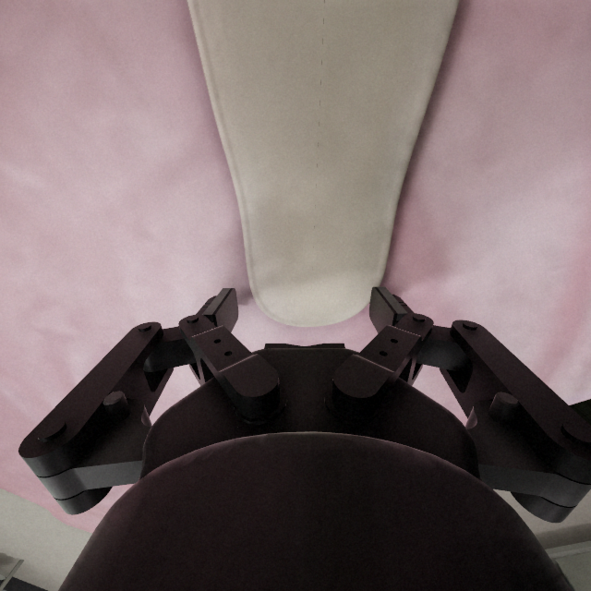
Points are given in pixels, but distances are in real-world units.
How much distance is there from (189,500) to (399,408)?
0.055 meters

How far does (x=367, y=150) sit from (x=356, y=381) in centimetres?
10.9

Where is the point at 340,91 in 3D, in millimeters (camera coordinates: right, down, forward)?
(20, -91, 104)

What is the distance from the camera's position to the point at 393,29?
95 mm

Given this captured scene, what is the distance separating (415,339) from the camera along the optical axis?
0.268 feet

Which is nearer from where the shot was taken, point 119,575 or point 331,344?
point 119,575

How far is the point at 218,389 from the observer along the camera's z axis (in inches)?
2.78

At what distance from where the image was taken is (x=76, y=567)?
0.028 meters

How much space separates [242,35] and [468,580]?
0.516 feet

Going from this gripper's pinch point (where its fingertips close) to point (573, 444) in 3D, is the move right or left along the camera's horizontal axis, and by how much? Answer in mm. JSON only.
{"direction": "right", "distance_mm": 57}

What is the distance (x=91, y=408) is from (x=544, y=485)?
0.116m

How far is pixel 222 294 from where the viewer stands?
0.136 metres

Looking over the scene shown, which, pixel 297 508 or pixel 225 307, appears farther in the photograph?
pixel 225 307

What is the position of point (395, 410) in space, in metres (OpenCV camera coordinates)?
(0.027, 0.031, 0.063)

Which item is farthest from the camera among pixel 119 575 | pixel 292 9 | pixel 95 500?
pixel 292 9

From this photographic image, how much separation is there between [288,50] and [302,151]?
37mm

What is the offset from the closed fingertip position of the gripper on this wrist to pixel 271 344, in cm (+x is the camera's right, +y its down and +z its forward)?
(-1.4, 1.8, -6.4)

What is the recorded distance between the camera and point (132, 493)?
0.031m

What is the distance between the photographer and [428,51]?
0.098 m

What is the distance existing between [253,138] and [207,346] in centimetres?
9.9

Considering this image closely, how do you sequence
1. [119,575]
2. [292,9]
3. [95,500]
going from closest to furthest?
1. [119,575]
2. [95,500]
3. [292,9]

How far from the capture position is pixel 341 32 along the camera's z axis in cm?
9.6

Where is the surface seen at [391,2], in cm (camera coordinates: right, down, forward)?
(3.8, -11.5, 9.2)

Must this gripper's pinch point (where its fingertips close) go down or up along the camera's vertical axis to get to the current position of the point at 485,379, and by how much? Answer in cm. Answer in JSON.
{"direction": "down", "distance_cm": 2.6}

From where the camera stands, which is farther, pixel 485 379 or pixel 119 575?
pixel 485 379

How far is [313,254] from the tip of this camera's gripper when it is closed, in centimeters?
3.1

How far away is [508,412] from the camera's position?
0.064 m
